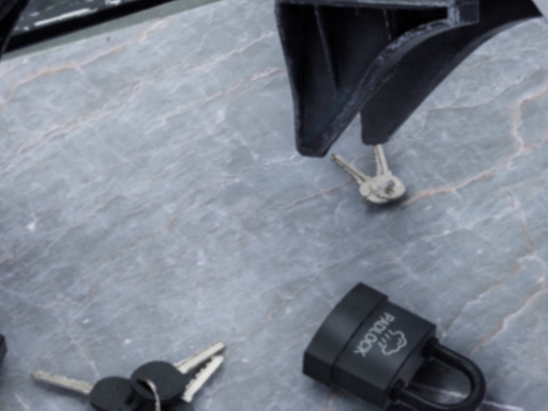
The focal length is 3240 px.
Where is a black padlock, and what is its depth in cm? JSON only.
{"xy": [373, 369], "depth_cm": 163.5}
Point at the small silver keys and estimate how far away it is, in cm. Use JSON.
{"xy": [374, 187], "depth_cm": 174.1}
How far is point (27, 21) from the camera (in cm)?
185.1
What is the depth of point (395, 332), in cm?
164.8
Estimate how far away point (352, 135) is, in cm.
177.7
